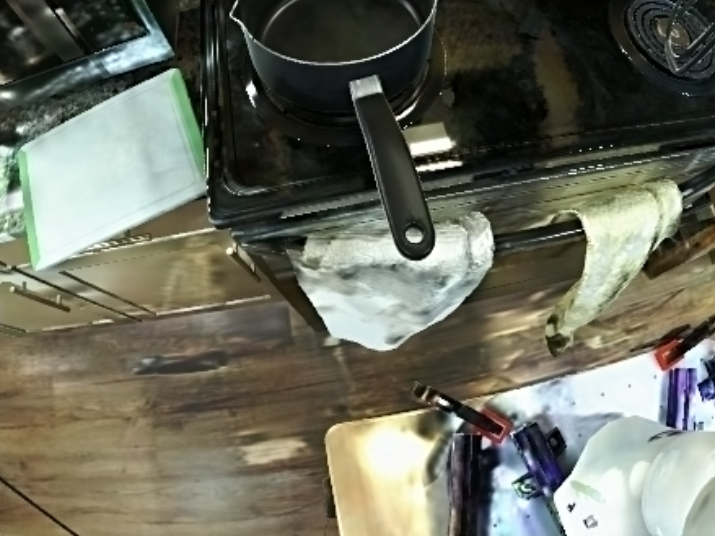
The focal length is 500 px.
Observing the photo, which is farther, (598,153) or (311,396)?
(311,396)

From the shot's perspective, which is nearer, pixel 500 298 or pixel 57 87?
pixel 57 87

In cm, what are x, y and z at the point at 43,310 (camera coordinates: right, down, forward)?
(-75.9, 11.6, 105.6)

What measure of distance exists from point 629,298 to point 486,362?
48.7 cm

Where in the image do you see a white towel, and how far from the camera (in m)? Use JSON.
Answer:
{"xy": [370, 292], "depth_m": 0.611}

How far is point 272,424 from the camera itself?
1.316 m

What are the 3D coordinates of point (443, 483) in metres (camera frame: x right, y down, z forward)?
(0.103, 0.251, 0.548)

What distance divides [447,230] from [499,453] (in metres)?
0.265

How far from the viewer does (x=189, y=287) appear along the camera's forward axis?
1056 millimetres

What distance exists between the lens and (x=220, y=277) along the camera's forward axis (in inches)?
40.25

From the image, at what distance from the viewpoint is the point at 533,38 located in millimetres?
542

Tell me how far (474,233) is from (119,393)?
4.034 feet

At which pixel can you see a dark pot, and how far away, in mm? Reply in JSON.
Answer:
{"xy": [364, 25], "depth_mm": 533}

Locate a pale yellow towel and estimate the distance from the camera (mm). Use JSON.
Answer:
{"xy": [645, 225], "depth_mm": 537}

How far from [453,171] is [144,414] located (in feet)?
3.993

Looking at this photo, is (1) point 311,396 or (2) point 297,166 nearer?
(2) point 297,166

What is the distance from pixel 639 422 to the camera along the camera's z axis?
0.486m

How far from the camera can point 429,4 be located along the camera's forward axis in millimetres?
486

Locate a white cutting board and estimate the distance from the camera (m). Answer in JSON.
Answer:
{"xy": [135, 166], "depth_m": 0.570}

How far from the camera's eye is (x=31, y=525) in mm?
1236

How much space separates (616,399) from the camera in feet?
1.808
